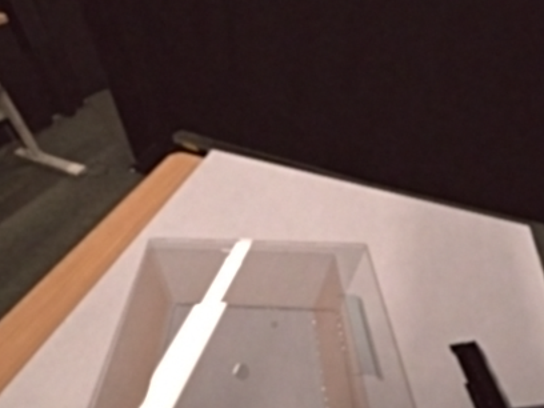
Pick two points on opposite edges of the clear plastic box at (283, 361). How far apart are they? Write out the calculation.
Real size: about 19.1 cm
Edge pixels: (105, 357), (403, 365)
Size in the image = sqrt((403 - 105)^2 + (365 - 357)^2) = 298 px
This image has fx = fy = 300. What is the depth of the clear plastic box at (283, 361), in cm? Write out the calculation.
Depth = focal length * real size / size in the image = 300 * 19.1 / 298 = 19.2 cm
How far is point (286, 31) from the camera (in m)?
1.210
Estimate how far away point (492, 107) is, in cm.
107.7
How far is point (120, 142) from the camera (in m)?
1.853
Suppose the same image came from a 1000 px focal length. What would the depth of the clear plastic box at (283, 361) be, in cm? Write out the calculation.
Depth = focal length * real size / size in the image = 1000 * 19.1 / 298 = 64.1 cm
